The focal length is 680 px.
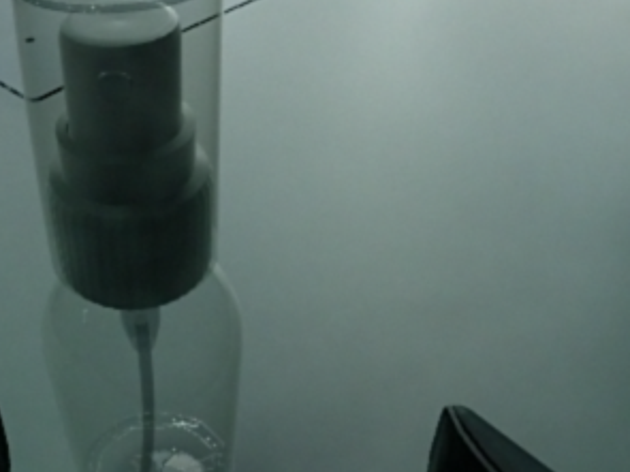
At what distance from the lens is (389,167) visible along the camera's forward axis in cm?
24.9

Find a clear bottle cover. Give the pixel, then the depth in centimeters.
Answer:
[101, 101], 6.4 centimeters

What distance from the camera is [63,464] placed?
14.7 centimetres

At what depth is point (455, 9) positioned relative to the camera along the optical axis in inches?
14.72

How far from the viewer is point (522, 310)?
0.202 meters

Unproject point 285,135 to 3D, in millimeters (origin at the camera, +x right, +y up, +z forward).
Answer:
(-11, 38, 258)

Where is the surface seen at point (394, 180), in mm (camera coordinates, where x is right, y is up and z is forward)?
(28, 20, 244)

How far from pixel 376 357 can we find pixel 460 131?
0.125 meters

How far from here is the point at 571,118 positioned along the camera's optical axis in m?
0.294

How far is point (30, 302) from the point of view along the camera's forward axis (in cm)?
18.2

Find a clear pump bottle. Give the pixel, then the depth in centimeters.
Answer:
(180,359), 9.2 centimeters

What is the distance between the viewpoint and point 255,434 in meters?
0.161

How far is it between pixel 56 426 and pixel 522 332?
13.1cm

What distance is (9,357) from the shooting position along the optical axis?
0.166 meters
